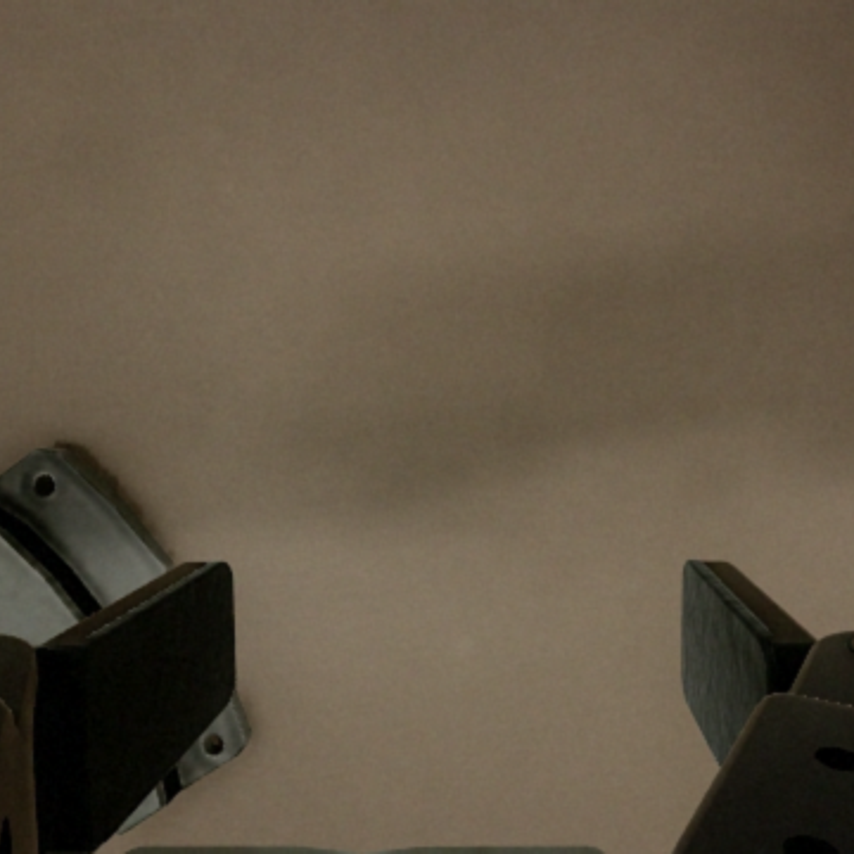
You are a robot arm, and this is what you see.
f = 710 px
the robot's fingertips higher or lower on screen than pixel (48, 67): lower
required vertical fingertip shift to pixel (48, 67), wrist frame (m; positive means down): -0.111
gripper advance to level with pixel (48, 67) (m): 0.060
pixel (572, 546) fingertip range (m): 0.060
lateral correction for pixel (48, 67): left
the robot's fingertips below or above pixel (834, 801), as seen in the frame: above
